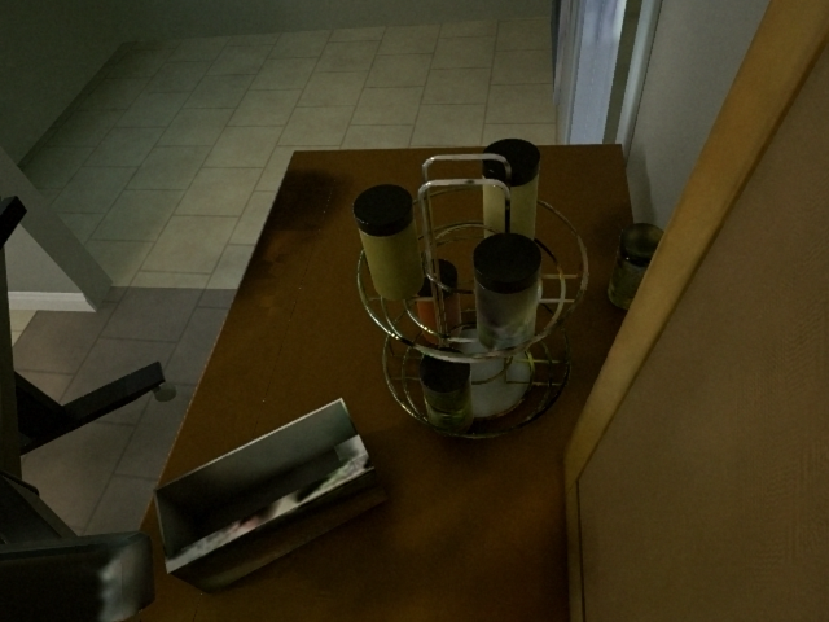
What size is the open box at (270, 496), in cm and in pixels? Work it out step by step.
Actual size ≈ 17.1 cm
Endpoints: (163, 550), (365, 449)
Size in the image = √((365 - 163)² + (550 - 449)²) = 226 px
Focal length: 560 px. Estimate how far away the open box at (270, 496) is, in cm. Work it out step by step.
Distance from the camera = focal length · actual size / size in the image = 560 · 17.1 / 226 = 42.4 cm
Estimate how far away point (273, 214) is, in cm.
76.2
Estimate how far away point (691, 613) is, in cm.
22.4
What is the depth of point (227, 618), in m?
0.46
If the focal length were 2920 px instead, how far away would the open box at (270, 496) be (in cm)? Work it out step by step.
Distance from the camera = focal length · actual size / size in the image = 2920 · 17.1 / 226 = 220.9 cm
